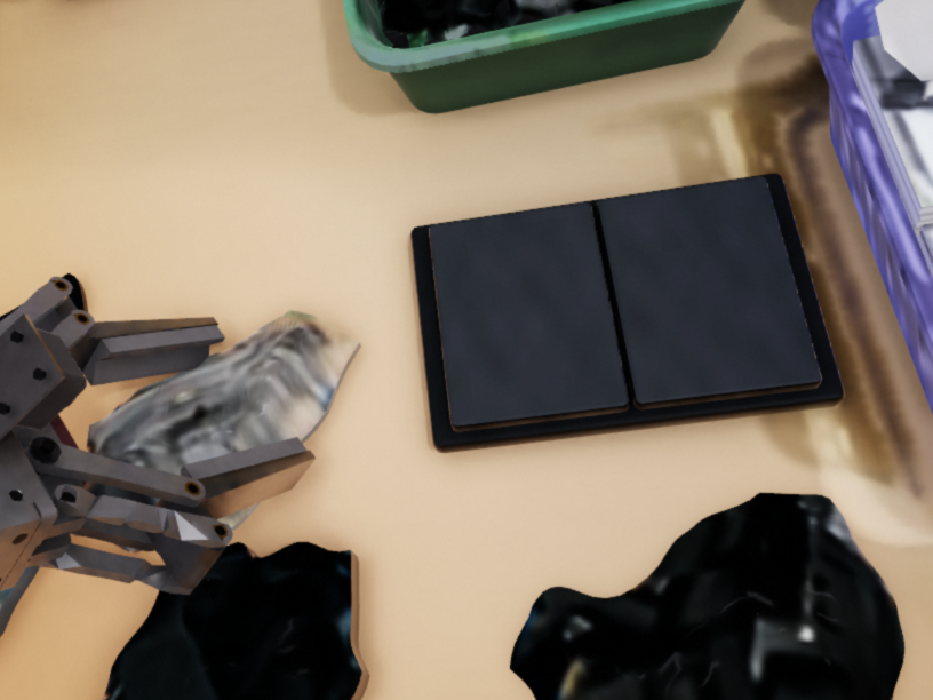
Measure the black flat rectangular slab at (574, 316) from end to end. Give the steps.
True span: about 15.7 cm
Edge pixels: (420, 335), (815, 288)
Apparent span = sqrt((815 - 420)^2 + (335 - 288)^2) = 398 px
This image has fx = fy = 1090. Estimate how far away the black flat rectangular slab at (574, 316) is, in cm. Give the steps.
Depth = focal length * true span / apparent span = 1090 * 15.7 / 398 = 43.0 cm
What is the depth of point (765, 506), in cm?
40.4
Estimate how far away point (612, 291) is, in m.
0.44
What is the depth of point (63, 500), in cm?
34.8
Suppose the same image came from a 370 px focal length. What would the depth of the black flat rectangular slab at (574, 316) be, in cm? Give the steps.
Depth = focal length * true span / apparent span = 370 * 15.7 / 398 = 14.6 cm
